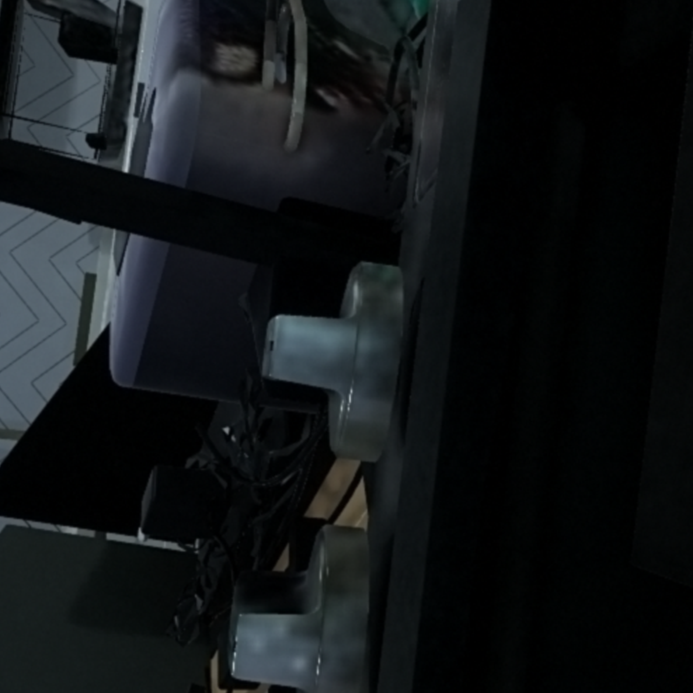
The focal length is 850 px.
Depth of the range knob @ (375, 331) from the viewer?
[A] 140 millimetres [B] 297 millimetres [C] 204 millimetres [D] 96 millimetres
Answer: C
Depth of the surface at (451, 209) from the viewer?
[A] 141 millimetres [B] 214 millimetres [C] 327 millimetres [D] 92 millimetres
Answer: A
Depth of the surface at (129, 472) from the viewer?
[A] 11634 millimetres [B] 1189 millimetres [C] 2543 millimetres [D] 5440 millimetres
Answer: B
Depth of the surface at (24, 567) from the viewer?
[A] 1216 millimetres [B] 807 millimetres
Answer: A
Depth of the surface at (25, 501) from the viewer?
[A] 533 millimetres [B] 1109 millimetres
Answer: B
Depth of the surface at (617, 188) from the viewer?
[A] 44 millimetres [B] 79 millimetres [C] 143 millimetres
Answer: C
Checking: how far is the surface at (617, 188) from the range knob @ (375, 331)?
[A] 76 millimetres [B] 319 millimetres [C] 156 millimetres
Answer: A
